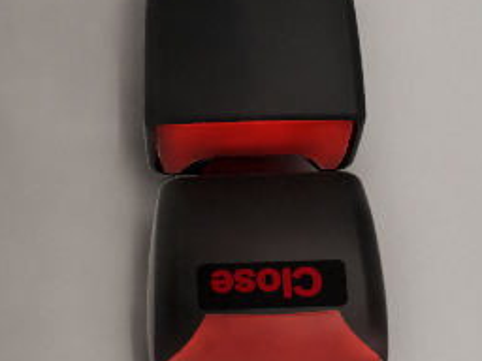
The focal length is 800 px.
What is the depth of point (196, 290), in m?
0.160
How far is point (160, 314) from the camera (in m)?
0.161
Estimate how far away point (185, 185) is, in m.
0.173
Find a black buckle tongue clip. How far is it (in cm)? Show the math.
Position in the image: (285, 284)
Edges: (148, 271), (384, 271)
Size in pixels = 384 - 148 = 236 px
True size ≈ 4.8 cm
Distance = focal length · true size / size in pixels = 800 · 4.8 / 236 = 16.3 cm
